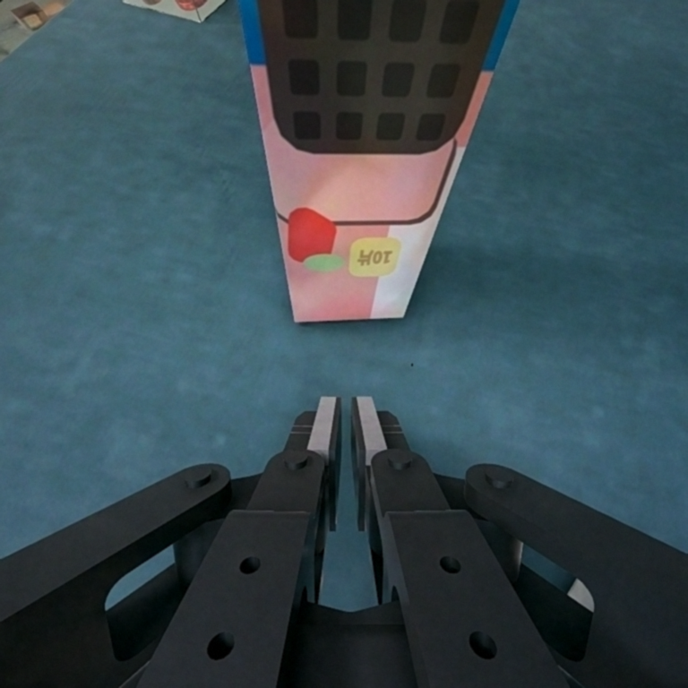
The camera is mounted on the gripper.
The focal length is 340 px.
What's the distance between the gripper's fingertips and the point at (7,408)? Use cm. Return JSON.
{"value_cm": 15.8}
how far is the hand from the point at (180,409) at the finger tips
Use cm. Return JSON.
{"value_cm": 8.4}
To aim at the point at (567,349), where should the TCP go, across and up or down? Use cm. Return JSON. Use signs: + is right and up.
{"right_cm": 10.4, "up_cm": 1.5}
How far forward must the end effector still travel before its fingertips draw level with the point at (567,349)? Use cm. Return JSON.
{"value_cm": 5.3}
